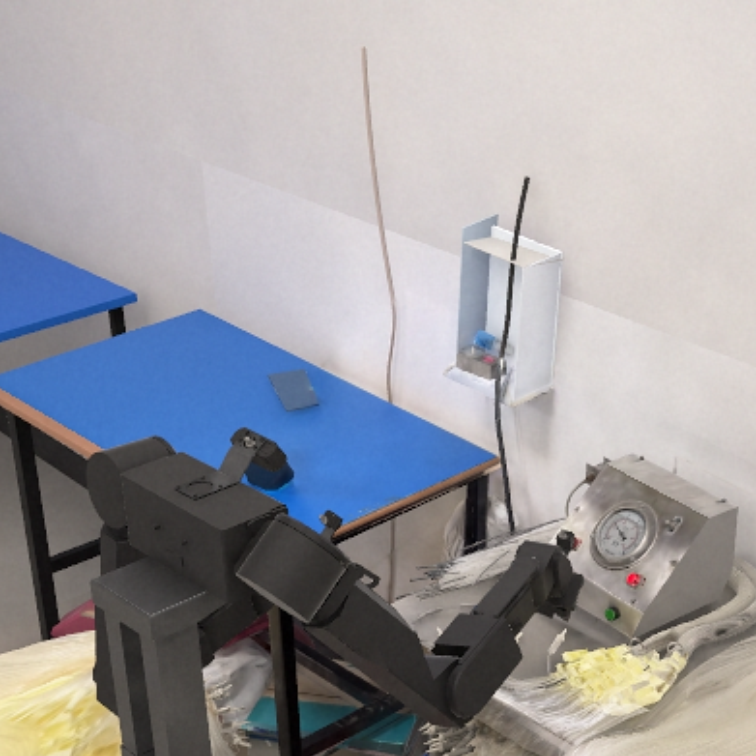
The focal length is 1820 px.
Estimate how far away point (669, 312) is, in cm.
328.7
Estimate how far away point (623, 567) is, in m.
3.126
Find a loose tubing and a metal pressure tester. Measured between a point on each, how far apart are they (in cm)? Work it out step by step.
Loose tubing: pixel (476, 573), depth ≈ 331.3 cm
Metal pressure tester: pixel (644, 517), depth ≈ 314.7 cm
Difference across the image ≈ 31.4 cm
Depth difference = 331.3 - 314.7 = 16.6 cm
Straight-line distance = sqrt(difference across the image^2 + depth difference^2) = sqrt(31.4^2 + 16.6^2) = 35.5 cm
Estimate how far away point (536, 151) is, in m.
3.446
